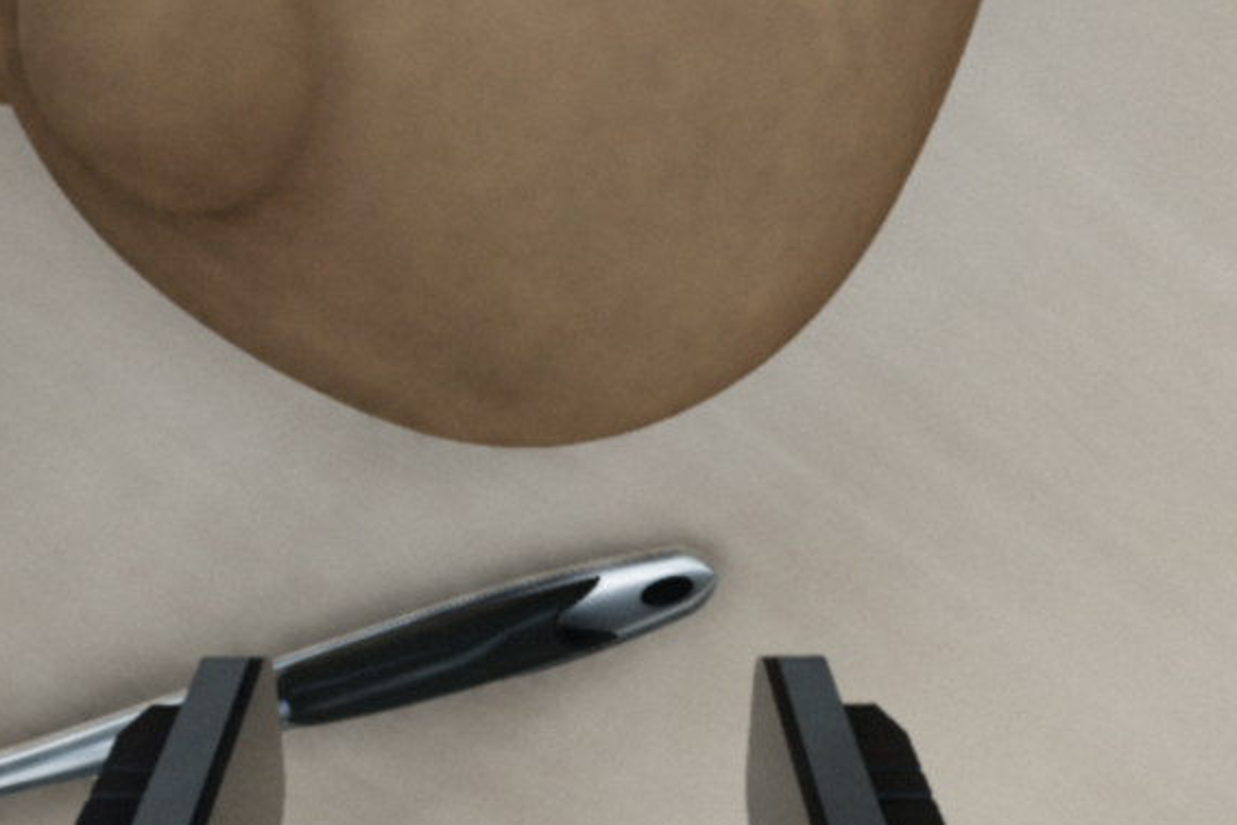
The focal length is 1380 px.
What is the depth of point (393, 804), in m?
0.30
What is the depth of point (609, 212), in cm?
15.7
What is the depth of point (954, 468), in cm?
28.4
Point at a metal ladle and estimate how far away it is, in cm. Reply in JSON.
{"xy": [446, 664], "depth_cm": 27.6}
